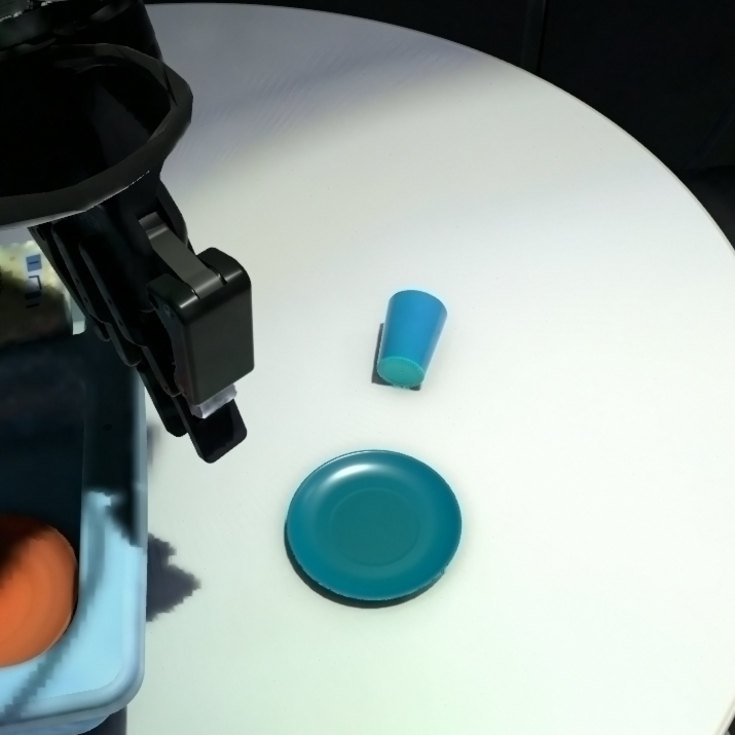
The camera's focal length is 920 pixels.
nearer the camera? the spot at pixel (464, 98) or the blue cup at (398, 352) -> blue cup at (398, 352)
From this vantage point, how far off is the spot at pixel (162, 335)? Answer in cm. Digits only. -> 33.4
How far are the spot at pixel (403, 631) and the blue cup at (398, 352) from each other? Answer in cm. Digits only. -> 17.1
